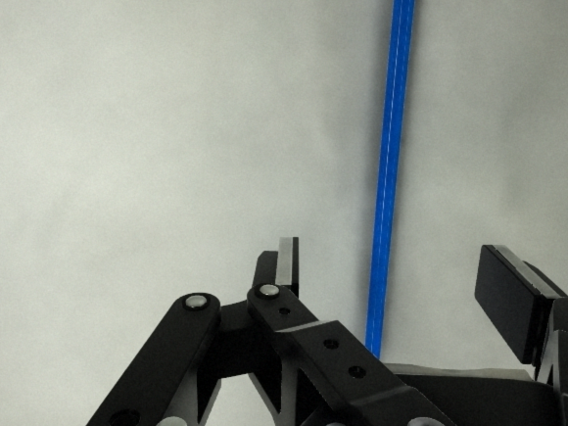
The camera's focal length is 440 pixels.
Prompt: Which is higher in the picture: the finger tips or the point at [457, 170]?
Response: the point at [457, 170]

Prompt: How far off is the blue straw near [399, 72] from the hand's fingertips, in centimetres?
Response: 7.5

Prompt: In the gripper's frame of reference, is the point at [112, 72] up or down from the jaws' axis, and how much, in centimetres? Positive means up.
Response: 6.5

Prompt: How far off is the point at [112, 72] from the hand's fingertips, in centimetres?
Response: 13.8

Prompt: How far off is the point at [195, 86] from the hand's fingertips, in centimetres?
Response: 10.7

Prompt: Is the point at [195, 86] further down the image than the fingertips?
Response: no

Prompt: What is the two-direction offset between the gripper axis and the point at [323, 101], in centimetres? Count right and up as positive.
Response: [-2.1, 5.4]

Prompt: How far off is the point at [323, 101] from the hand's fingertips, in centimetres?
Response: 7.2

